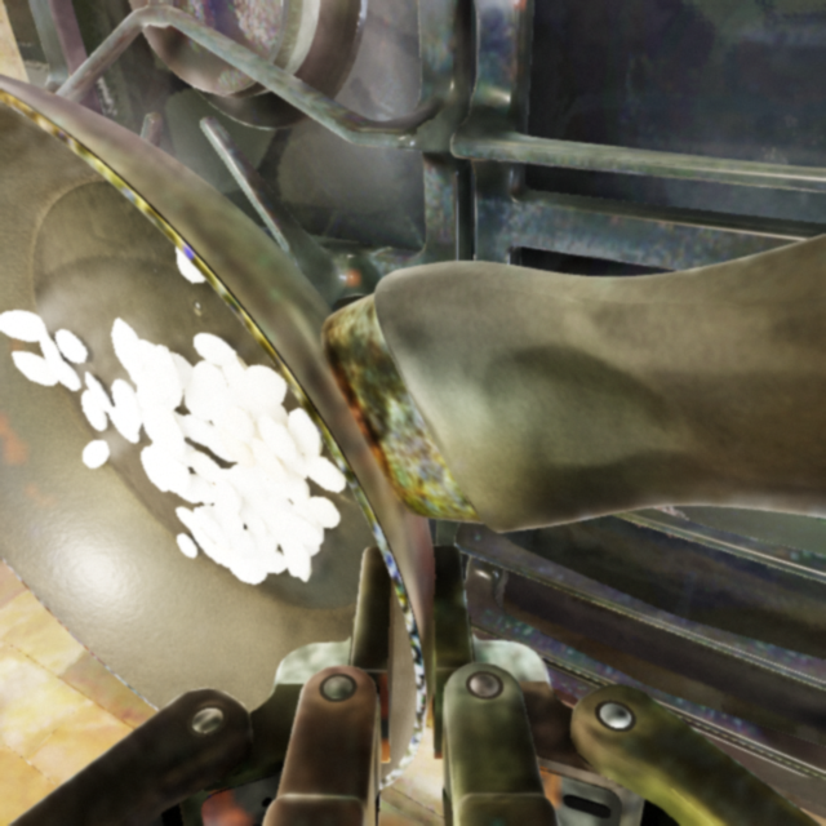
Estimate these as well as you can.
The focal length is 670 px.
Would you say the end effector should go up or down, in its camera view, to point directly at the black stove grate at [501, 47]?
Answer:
Up.
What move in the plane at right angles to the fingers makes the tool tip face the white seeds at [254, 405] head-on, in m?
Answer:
0.039 metres left, 0.029 metres up.
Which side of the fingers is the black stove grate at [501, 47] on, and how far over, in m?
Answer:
0.029 metres right.
